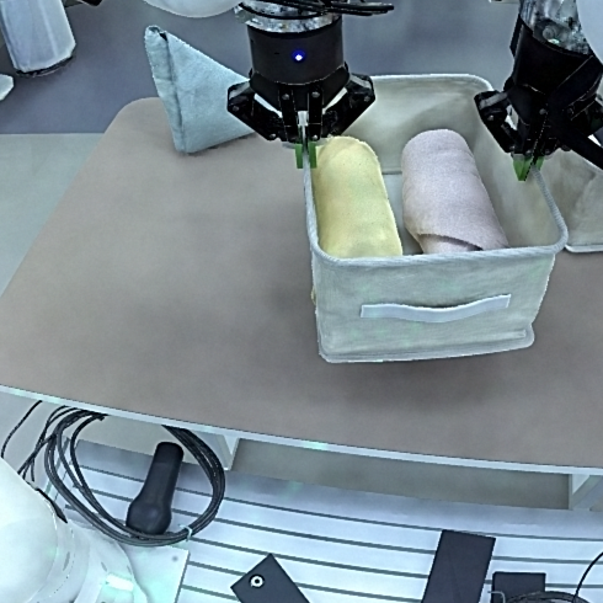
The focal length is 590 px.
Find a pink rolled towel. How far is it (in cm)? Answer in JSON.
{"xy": [441, 158], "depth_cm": 61.6}
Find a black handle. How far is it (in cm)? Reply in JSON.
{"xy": [151, 503], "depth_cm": 64.3}
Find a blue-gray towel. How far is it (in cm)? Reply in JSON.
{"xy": [198, 84], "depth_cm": 82.0}
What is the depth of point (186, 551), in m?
0.631
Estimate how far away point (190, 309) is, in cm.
70.4
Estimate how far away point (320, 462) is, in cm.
147.6
